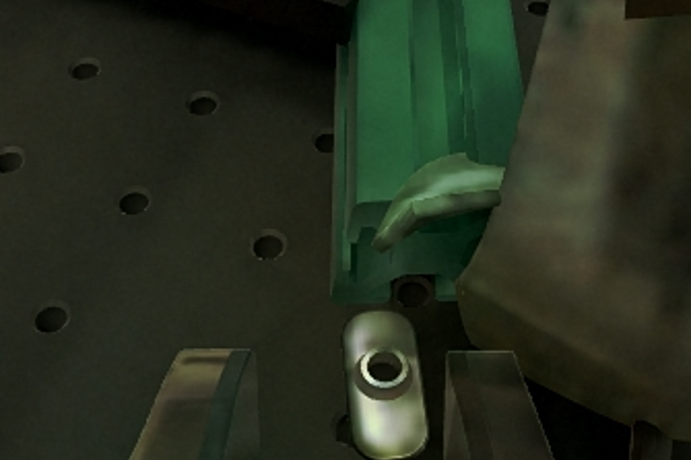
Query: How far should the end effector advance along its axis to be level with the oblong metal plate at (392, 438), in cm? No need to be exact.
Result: Close to 4 centimetres.
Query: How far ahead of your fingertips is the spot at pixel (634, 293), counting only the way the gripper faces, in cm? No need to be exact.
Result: Around 2 centimetres forward.
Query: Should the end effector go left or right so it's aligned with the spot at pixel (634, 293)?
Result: right
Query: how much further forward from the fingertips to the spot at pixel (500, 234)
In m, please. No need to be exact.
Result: 0.03 metres in the pointing direction.
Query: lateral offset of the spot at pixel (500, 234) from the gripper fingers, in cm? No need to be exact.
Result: That's 2 centimetres right.
